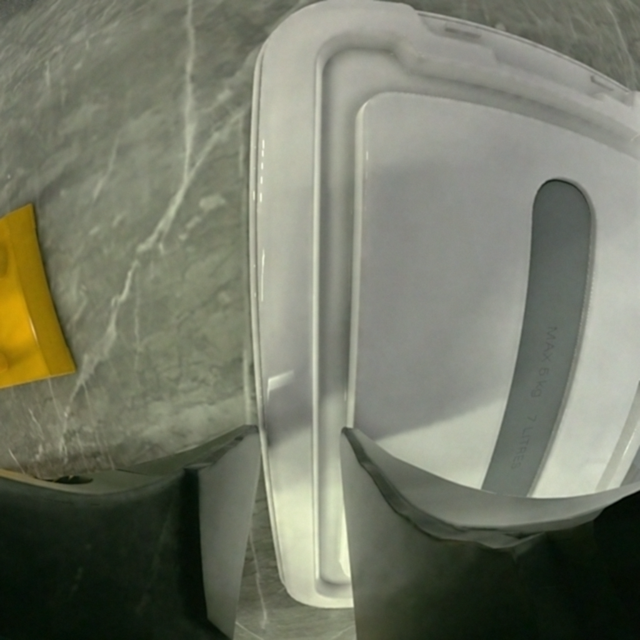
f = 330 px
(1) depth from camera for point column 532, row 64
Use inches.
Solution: Looks like 3.2 inches.
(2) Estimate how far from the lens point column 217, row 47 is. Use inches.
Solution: Estimated at 3.5 inches.
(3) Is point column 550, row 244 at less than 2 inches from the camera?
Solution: nope
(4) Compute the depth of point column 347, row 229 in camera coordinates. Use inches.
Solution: I'd say 4.0 inches.
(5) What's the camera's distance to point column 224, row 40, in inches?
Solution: Somewhere near 3.5 inches.
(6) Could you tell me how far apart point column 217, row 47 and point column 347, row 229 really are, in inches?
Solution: Around 3.4 inches, point to point.
